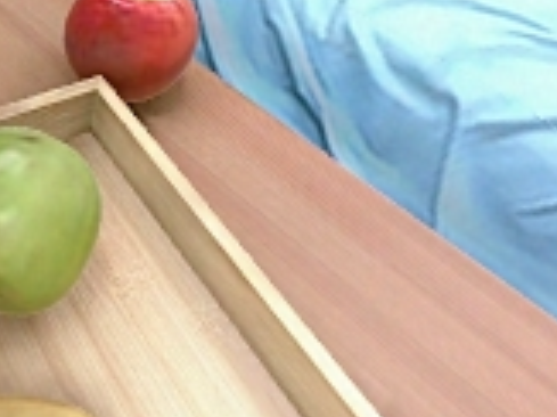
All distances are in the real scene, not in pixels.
[INFO] straight-line distance point column 381, row 360 to point column 210, row 76: 0.191m.
[INFO] the red apple located at column 148, row 39 range from camera: 0.294m.
[INFO] point column 179, row 5 depth value: 0.307m.
[INFO] point column 381, row 360/point column 42, row 172 closer to camera: Point column 42, row 172.
